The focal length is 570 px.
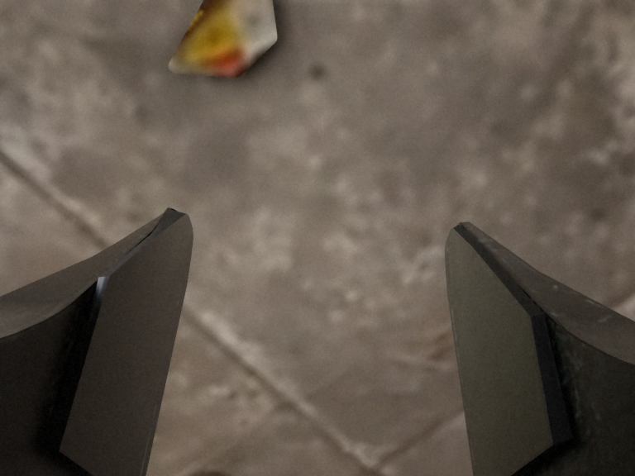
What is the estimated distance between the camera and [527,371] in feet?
0.30

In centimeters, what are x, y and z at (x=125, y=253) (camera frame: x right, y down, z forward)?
(-3.8, 0.3, 11.2)

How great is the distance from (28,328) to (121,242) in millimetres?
44

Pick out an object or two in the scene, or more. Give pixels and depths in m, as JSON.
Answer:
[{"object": "small yellow scrap", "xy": [222, 48], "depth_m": 0.179}]

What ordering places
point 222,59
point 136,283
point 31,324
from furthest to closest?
point 222,59
point 136,283
point 31,324

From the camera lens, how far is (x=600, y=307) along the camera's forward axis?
92 mm

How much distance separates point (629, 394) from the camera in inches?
2.63

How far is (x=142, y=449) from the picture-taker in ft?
0.39

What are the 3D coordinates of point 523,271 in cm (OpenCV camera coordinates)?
(3.9, 0.6, 10.8)

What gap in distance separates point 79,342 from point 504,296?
0.239 ft

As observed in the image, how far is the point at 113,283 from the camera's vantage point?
0.10 meters

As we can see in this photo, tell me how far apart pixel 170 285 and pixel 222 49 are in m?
0.08

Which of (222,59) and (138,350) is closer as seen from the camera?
(138,350)

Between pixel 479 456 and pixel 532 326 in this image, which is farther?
pixel 479 456

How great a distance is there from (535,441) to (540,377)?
0.43 inches

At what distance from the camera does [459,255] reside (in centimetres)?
13.7

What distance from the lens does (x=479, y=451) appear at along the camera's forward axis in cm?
12.0

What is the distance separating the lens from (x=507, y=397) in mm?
102
